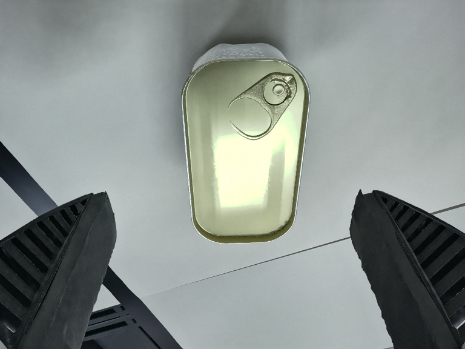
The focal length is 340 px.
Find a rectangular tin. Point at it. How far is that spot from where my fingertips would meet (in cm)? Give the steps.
Where the fingertips would meet: pixel (234, 212), depth ≈ 13.2 cm
Rectangular tin: pixel (237, 92), depth ≈ 14.6 cm
Forward = object depth − fingertip depth = 14.6 − 13.2 = 1.4 cm
Right of the fingertips ≈ 0.2 cm
Down from the fingertips ≈ -5.0 cm
Total distance = √(forward² + right² + down²) = √(1.4² + 0.2² + (-5.0)²) = 5.2 cm
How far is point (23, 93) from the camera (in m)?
0.19
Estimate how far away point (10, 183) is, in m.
0.22
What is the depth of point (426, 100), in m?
0.20
